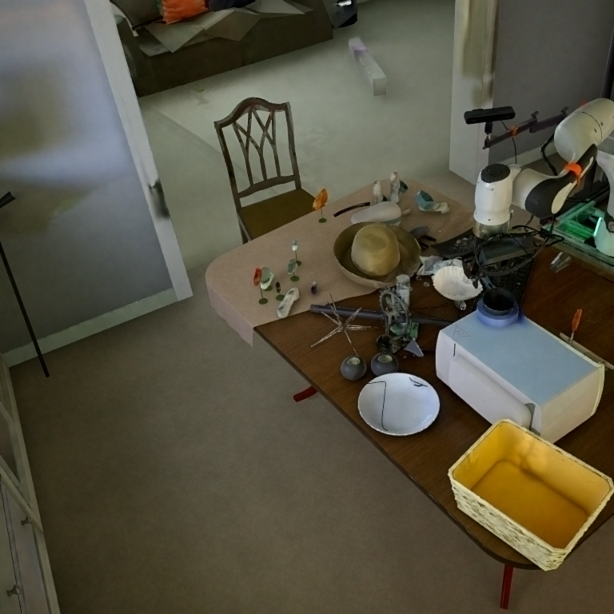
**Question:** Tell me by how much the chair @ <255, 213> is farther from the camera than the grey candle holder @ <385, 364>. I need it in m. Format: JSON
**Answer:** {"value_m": 1.42}

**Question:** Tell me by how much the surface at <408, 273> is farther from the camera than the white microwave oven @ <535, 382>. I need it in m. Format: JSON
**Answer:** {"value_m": 0.69}

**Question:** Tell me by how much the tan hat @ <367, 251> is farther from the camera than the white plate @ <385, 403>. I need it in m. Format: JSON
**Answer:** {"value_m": 0.36}

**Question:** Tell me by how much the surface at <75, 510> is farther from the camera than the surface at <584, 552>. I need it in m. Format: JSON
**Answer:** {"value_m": 0.36}

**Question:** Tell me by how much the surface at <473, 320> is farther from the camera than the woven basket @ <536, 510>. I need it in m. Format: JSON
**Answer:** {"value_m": 0.23}

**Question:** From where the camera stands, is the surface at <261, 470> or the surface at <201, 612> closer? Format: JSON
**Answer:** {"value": "surface at <201, 612>"}

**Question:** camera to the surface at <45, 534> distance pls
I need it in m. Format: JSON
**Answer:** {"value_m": 2.50}

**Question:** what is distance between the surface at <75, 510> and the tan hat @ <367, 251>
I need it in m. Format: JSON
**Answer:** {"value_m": 1.56}

